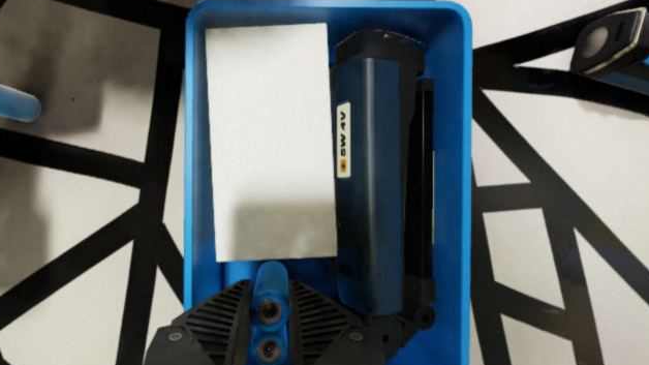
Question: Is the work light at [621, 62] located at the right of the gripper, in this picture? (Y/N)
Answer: Y.

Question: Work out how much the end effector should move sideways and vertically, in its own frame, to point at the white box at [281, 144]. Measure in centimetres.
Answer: The gripper should go 1 centimetre to the right and 8 centimetres up.

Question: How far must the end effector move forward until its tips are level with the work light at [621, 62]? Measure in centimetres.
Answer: 7 centimetres from the fingertips.

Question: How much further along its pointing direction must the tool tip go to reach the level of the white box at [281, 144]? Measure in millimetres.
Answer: The white box at [281, 144]: 14 millimetres.

